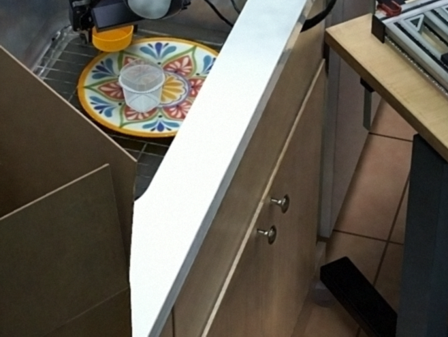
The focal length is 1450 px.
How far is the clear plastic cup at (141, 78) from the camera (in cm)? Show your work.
True span: about 8.4 cm
Opposite edges: (135, 60), (152, 108)
Span in pixels = sqrt((152 - 135)^2 + (108 - 60)^2) = 51 px
Distance from the camera = focal length * true span / span in pixels = 1450 * 8.4 / 51 = 238.8 cm
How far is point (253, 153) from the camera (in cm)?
216.2
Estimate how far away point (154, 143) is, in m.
2.307
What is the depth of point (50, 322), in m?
1.471
